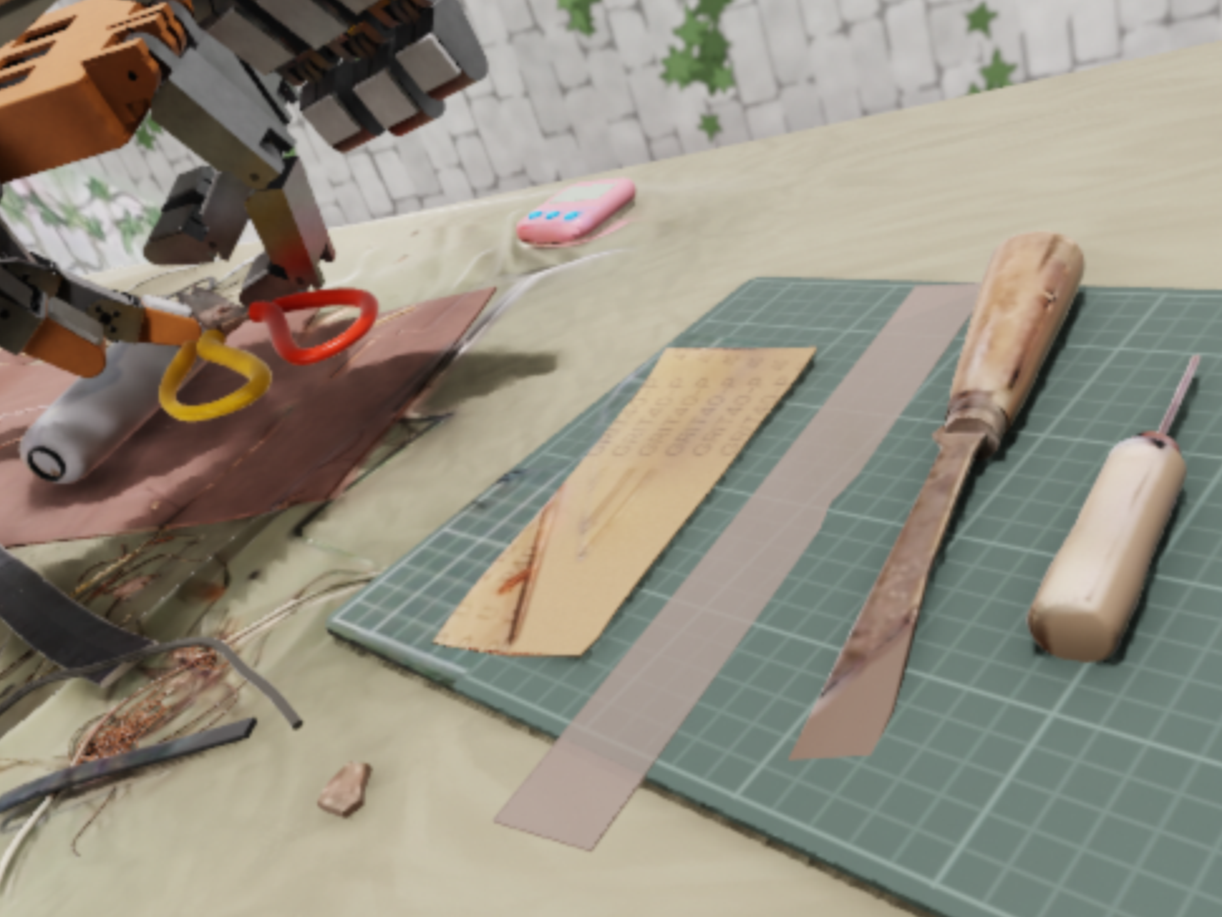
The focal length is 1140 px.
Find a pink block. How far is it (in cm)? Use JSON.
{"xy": [605, 195], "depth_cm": 76.5}
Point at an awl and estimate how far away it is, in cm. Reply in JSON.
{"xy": [1147, 472], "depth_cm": 33.7}
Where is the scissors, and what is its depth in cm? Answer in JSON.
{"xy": [215, 321], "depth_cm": 61.1}
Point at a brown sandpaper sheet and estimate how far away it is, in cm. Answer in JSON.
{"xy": [575, 542], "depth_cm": 44.3}
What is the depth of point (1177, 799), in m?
0.27
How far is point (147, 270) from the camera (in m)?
1.06
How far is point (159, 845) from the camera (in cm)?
38.7
